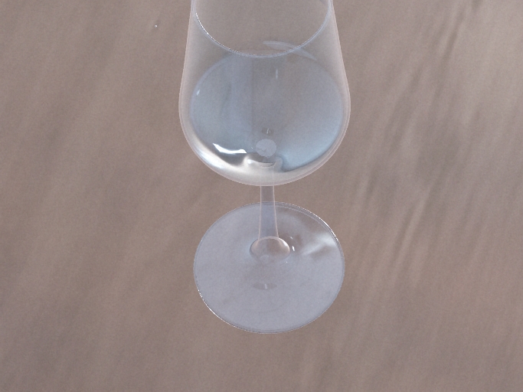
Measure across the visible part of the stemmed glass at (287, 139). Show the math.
True span ≈ 6.8 cm
Endpoints: (186, 139), (342, 139)
Span in pixels = 342 - 186 = 156 px
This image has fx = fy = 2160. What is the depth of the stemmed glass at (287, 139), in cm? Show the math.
Depth = focal length × true span / span in pixels = 2160 × 6.8 / 156 = 94.2 cm
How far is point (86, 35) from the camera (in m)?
1.160
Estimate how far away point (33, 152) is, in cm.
111.7
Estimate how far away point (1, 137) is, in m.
1.121
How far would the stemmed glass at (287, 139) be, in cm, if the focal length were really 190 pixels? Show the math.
Depth = focal length × true span / span in pixels = 190 × 6.8 / 156 = 8.3 cm
